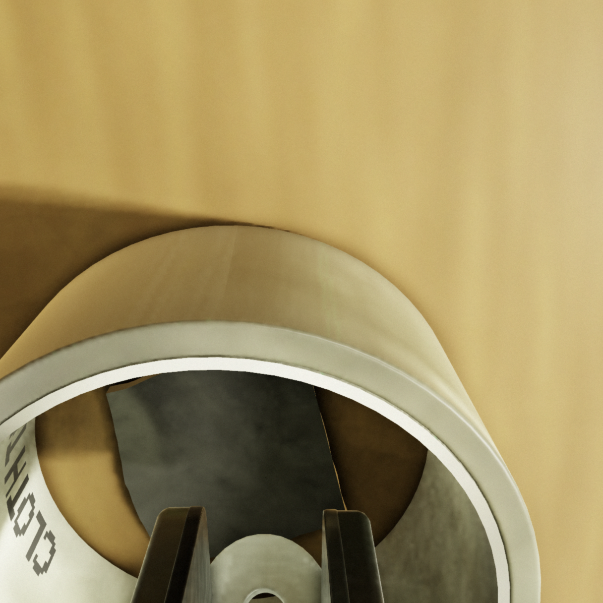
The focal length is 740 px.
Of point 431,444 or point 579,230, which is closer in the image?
point 431,444

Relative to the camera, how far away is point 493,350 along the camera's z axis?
0.458ft

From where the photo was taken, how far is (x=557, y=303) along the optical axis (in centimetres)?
13.7

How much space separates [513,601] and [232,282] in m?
0.06

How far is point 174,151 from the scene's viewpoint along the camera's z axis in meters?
0.12

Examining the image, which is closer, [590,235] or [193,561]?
[193,561]

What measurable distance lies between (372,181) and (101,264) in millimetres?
48

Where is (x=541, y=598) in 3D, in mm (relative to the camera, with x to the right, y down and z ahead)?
(52, 65, 160)

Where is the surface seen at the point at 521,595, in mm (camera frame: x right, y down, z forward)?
(30, 40, 99)

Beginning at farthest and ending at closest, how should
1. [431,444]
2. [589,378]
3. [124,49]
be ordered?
[589,378], [124,49], [431,444]

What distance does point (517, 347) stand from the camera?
0.14 meters

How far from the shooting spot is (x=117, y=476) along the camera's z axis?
14.6 centimetres

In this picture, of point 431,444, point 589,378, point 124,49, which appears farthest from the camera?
point 589,378

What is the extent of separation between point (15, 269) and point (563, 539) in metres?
0.12

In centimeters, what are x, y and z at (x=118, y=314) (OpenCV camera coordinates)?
(-2.3, 0.2, 9.1)

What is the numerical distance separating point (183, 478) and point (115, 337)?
0.07m

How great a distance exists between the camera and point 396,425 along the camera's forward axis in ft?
0.47

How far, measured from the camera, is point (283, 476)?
0.470 feet

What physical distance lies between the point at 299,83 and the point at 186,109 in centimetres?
1.9

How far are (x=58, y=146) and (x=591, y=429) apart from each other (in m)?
0.11

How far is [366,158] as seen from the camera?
0.414 feet

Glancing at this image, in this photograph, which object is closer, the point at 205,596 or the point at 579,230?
the point at 205,596

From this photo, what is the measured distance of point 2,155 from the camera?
12.4 cm
